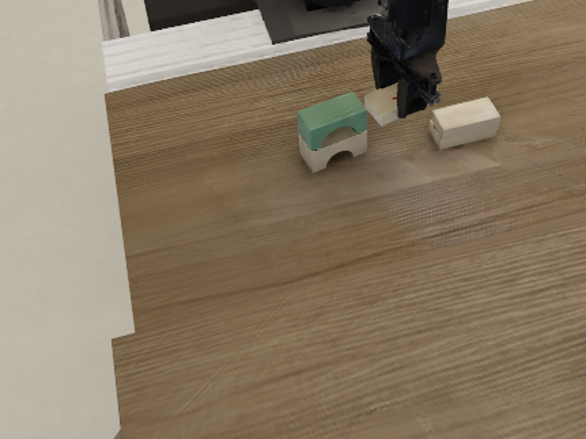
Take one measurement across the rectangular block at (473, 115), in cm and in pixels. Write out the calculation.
Real size: about 6.3 cm
Opposite edges: (435, 125), (497, 110)
Apparent size = sqrt((497 - 435)^2 + (125 - 110)^2) = 64 px
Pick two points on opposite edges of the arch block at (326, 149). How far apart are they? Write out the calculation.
Real size: about 6.7 cm
Opposite edges: (300, 154), (366, 142)
Apparent size = sqrt((366 - 300)^2 + (154 - 142)^2) = 67 px
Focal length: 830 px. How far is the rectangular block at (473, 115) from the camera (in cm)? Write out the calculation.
Depth = focal length * real size / apparent size = 830 * 6.3 / 64 = 81.7 cm
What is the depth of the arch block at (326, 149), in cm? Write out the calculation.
Depth = focal length * real size / apparent size = 830 * 6.7 / 67 = 83.0 cm
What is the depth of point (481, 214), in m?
0.769
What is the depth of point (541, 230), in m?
0.592
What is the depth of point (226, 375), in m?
0.529
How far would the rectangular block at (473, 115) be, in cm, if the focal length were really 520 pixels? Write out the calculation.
Depth = focal length * real size / apparent size = 520 * 6.3 / 64 = 51.2 cm
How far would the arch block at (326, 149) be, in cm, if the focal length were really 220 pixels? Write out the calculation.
Depth = focal length * real size / apparent size = 220 * 6.7 / 67 = 22.0 cm
